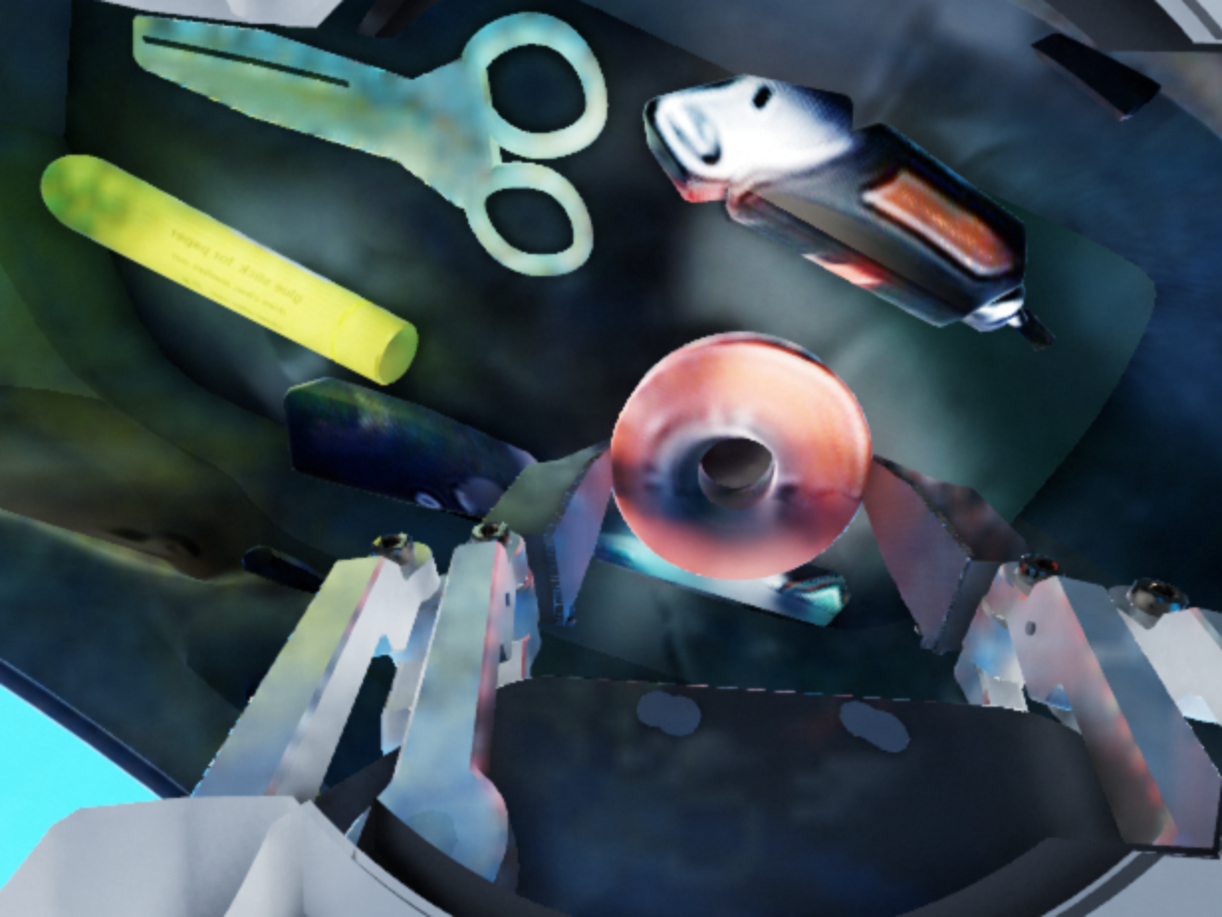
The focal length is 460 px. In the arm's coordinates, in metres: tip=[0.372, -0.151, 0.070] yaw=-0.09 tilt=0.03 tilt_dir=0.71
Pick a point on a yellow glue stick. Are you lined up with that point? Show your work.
Yellow glue stick: pixel (225, 280)
Spot straight below the gripper: (725, 396)
Error right in the picture ≈ -0.165 m
Error up in the picture ≈ 0.038 m
Picture right, in the arm's axes = (cos(yaw), sin(yaw)) = (cos(-0.09), sin(-0.09)) = (0.996, -0.090)
Picture up, in the arm's axes = (-sin(yaw), cos(yaw)) = (0.090, 0.996)
Move = error right × picture right + error up × picture up = -0.165 × (0.996, -0.090) + 0.038 × (0.090, 0.996) = (-0.161, 0.053) m
New position = tip + move = (0.372, -0.151) + (-0.161, 0.053) = (0.211, -0.098) m
Length of the move = √((-0.161)² + 0.053²) = 0.169 m
Lined up (within 0.02 m)? 0.169 ≥ 0.02, so no
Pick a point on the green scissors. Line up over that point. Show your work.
Green scissors: pixel (459, 147)
Spot straight below the gripper: (725, 396)
Error right in the picture ≈ -0.089 m
Error up in the picture ≈ 0.077 m
Picture right, in the arm's axes = (cos(yaw), sin(yaw)) = (cos(-0.09), sin(-0.09)) = (0.996, -0.090)
Picture up, in the arm's axes = (-sin(yaw), cos(yaw)) = (0.090, 0.996)
Move = error right × picture right + error up × picture up = -0.089 × (0.996, -0.090) + 0.077 × (0.090, 0.996) = (-0.082, 0.085) m
New position = tip + move = (0.372, -0.151) + (-0.082, 0.085) = (0.290, -0.066) m
Length of the move = √((-0.082)² + 0.085²) = 0.118 m
Lined up already (within 0.02 m)? 0.118 ≥ 0.02, so no
